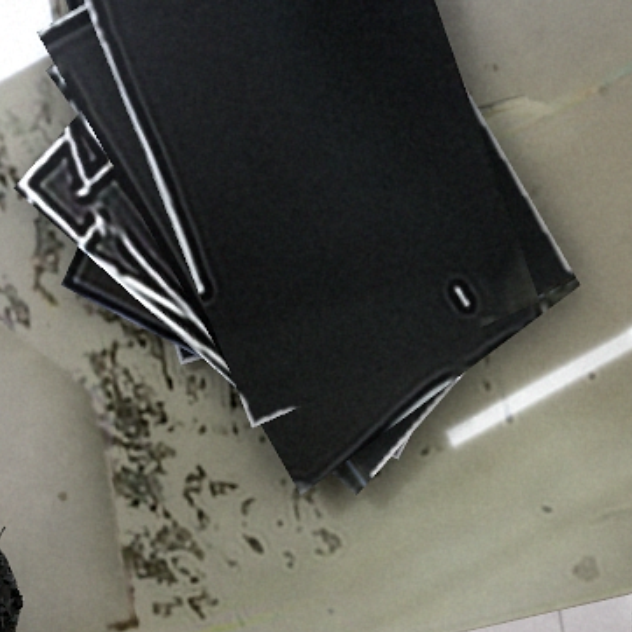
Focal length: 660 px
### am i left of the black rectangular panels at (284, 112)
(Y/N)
N

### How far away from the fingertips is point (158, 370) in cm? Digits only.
9.3

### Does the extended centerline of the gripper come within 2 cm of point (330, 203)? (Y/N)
N

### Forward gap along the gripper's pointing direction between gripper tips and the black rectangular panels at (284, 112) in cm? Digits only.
9.2

